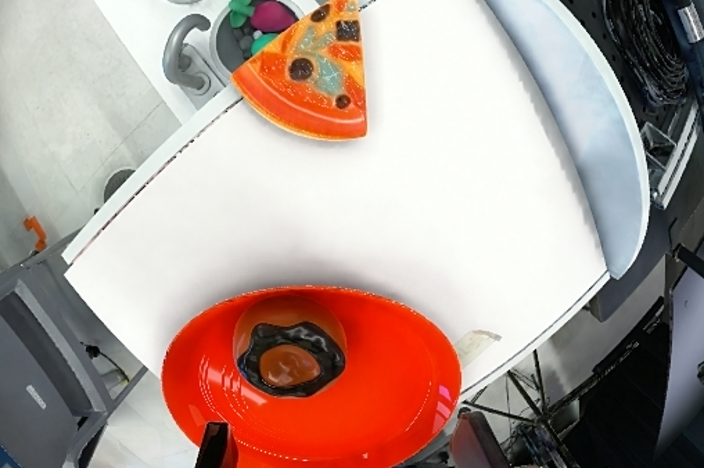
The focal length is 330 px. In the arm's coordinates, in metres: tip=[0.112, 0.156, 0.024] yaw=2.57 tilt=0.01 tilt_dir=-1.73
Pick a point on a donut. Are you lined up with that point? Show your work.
Donut: at (305, 352)
Where the gripper would land: (335, 326)
Offset right in the image ~ -0.015 m
Offset up in the image ~ -0.008 m
Image right, in the arm's axes = (cos(yaw), sin(yaw)) = (cos(2.57), sin(2.57)) = (-0.841, 0.541)
Image up, in the arm's axes = (-sin(yaw), cos(yaw)) = (-0.541, -0.841)
Move = offset right * image right + offset up * image up = -0.015 * (-0.841, 0.541) + (-0.008) * (-0.541, -0.841) = (0.017, -0.001) m
New position = tip + move = (0.112, 0.156) + (0.017, -0.001) = (0.129, 0.155) m
Length of the move = sqrt(0.017**2 + (-0.001)**2) = 0.017 m
Lined up (within 0.02 m)? 0.017 < 0.02, so yes
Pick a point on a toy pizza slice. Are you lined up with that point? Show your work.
Toy pizza slice: at (313, 50)
Where the gripper would land: (335, 326)
Offset right in the image ~ -0.011 m
Offset up in the image ~ 0.128 m
Image right, in the arm's axes = (cos(yaw), sin(yaw)) = (cos(2.57), sin(2.57)) = (-0.841, 0.541)
Image up, in the arm's axes = (-sin(yaw), cos(yaw)) = (-0.541, -0.841)
Move = offset right * image right + offset up * image up = -0.011 * (-0.841, 0.541) + 0.128 * (-0.541, -0.841) = (-0.060, -0.114) m
New position = tip + move = (0.112, 0.156) + (-0.060, -0.114) = (0.052, 0.042) m
Length of the move = sqrt((-0.060)**2 + (-0.114)**2) = 0.129 m
Lined up (within 0.02 m)? 0.129 >= 0.02, so no
